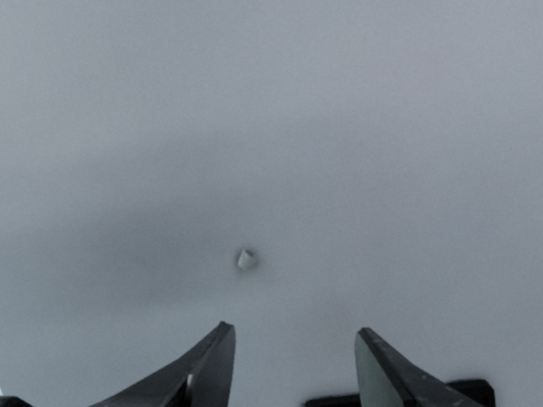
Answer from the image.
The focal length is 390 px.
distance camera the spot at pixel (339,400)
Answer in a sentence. I'd estimate 0.420 meters.
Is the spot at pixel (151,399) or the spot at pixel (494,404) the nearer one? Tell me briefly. The spot at pixel (151,399).
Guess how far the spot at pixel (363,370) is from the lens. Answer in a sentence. That's 0.128 meters.
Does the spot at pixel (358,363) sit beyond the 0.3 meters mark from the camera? no
